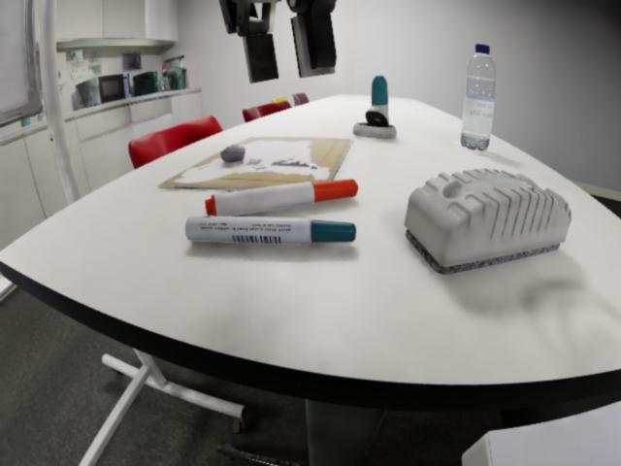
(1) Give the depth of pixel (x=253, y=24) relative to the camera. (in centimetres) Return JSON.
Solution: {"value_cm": 17.0}
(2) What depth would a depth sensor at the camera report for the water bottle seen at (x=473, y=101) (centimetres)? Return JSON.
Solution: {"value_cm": 45.2}
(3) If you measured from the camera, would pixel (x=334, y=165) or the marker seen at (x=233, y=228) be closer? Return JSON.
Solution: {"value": "marker seen at (x=233, y=228)"}
